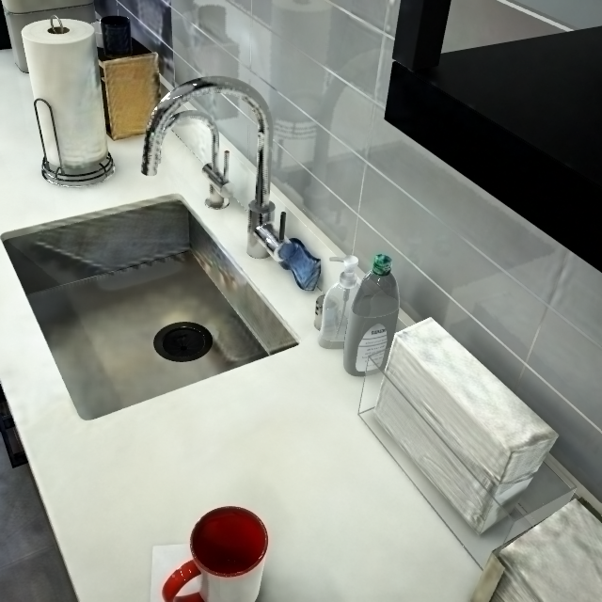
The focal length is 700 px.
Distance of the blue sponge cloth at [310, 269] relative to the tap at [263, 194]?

Approx. 0.169 m.

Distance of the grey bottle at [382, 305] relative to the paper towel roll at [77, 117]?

Approx. 0.825 m.

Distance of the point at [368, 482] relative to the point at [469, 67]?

Approx. 0.666 m.

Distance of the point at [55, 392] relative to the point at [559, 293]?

Approx. 0.766 m.

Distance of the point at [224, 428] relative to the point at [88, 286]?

Approx. 0.668 m.

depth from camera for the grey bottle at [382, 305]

Approx. 1.088 m.

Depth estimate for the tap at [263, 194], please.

Approx. 1.335 m.

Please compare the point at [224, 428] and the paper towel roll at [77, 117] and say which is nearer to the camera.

The point at [224, 428].

